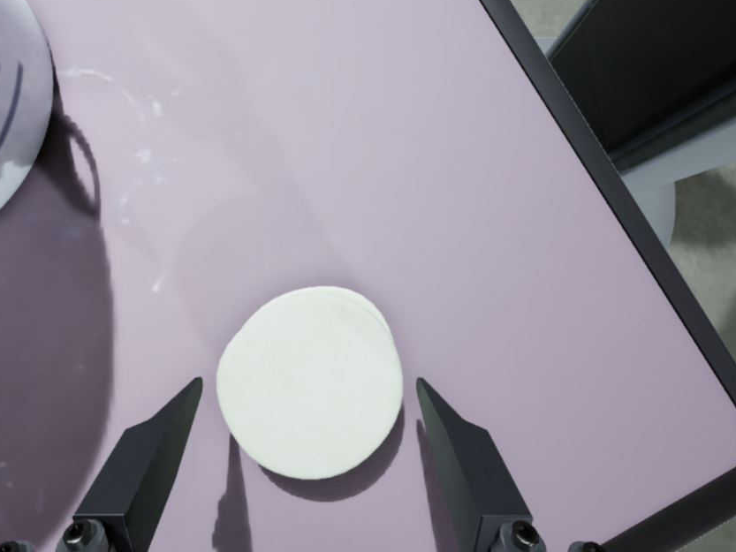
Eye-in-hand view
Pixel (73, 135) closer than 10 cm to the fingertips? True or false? false
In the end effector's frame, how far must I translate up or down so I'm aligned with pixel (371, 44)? up 13.2 cm
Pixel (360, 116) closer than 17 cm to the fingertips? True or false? true
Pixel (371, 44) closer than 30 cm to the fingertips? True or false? true
